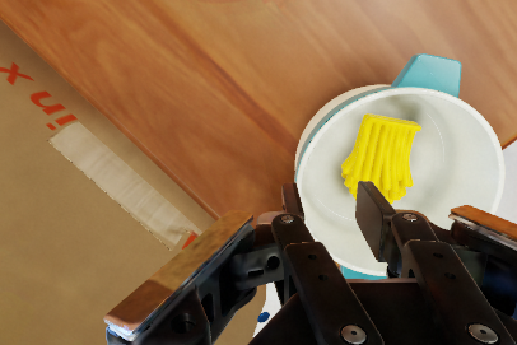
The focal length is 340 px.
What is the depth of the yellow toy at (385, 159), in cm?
22.9
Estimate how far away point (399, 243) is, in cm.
11.0
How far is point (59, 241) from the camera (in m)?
0.213
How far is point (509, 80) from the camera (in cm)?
24.3
